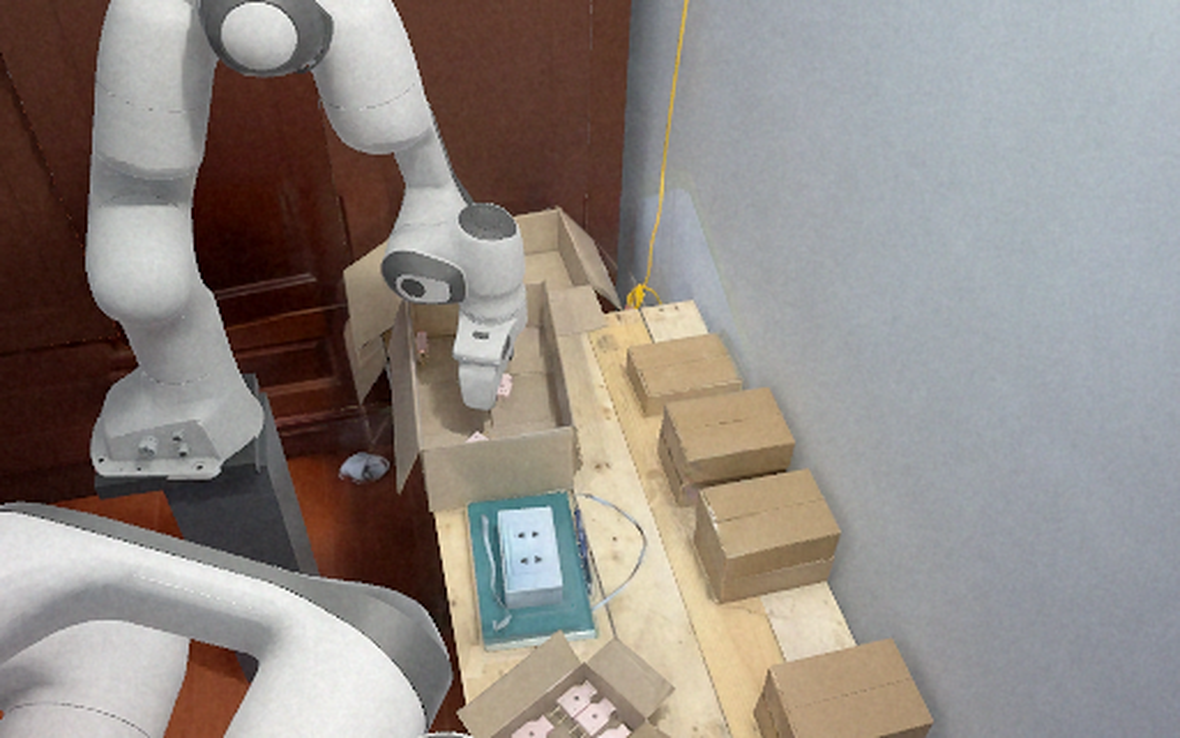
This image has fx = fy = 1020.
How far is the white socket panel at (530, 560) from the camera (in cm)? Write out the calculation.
Physical size ≈ 12.2 cm
Endpoints: (525, 509), (535, 606)
Size in pixels = √((535 − 525)² + (606 − 509)²) = 98 px
Depth = focal length × physical size ÷ size in pixels = 1020 × 12.2 ÷ 98 = 127.0 cm
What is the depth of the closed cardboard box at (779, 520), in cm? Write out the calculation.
Physical size ≈ 15.2 cm
Endpoints: (705, 537), (829, 509)
Size in pixels = √((829 − 705)² + (537 − 509)²) = 127 px
Depth = focal length × physical size ÷ size in pixels = 1020 × 15.2 ÷ 127 = 122.1 cm
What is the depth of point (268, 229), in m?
1.684
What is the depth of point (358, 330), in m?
1.652
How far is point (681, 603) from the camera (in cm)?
125.4
